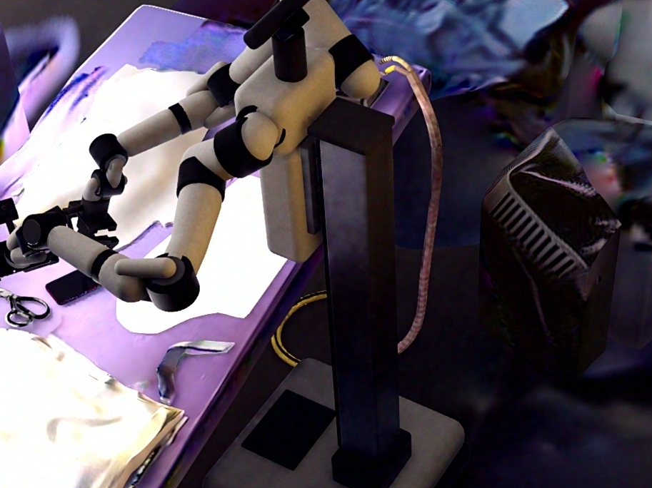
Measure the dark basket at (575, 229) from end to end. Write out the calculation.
True size ≈ 60.0 cm
Endpoints: (532, 361), (561, 137)
Apparent size = sqrt((561 - 532)^2 + (361 - 137)^2) = 226 px
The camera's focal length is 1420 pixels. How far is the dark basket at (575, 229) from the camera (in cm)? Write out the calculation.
Distance from the camera = focal length * true size / apparent size = 1420 * 60.0 / 226 = 377.0 cm
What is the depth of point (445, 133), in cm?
383.0
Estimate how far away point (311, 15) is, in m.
2.683
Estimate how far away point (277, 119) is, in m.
2.553
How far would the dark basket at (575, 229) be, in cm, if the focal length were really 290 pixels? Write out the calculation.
Distance from the camera = focal length * true size / apparent size = 290 * 60.0 / 226 = 77.0 cm
